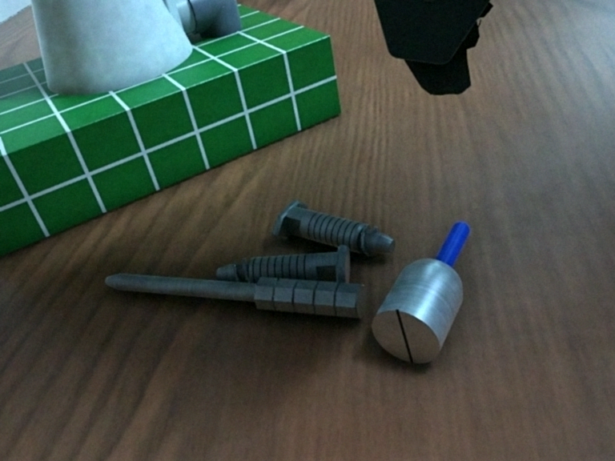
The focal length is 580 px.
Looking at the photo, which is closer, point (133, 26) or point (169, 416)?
point (169, 416)

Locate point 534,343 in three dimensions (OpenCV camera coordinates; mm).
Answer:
(65, 32, 166)

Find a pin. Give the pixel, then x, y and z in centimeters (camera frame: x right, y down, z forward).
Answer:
[337, 298], at (0.9, 2.1, 18.0)

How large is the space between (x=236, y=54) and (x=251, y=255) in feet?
0.380

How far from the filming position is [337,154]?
10.84 inches

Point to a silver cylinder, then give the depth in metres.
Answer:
(411, 327), 0.159 metres

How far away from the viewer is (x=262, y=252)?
0.733 ft

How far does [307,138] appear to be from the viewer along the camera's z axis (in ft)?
0.964

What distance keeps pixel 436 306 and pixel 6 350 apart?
14.7 cm

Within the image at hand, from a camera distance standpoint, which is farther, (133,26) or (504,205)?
(133,26)

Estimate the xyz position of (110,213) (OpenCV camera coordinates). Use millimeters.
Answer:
(-90, -8, 267)

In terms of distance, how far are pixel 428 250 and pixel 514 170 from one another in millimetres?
62

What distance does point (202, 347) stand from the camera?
188 millimetres

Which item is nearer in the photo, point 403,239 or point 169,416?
point 169,416

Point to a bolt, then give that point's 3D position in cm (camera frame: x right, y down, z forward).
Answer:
(354,231), at (1.7, 0.0, 20.6)

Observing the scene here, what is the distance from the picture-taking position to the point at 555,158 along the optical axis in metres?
0.242

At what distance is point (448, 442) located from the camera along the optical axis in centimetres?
14.6

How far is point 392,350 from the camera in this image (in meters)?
0.169

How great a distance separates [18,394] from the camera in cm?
18.5

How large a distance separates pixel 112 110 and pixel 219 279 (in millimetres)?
99
